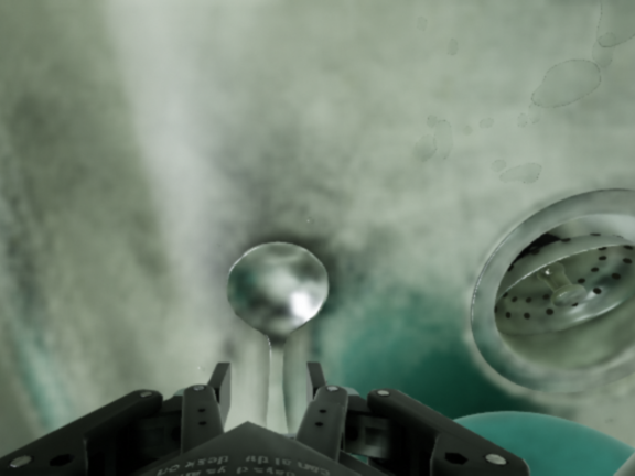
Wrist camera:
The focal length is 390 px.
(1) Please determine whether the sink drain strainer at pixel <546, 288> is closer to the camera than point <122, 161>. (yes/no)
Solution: No.
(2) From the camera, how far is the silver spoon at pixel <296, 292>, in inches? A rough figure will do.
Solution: About 7 inches.
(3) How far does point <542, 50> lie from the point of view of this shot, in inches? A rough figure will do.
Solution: About 6 inches.
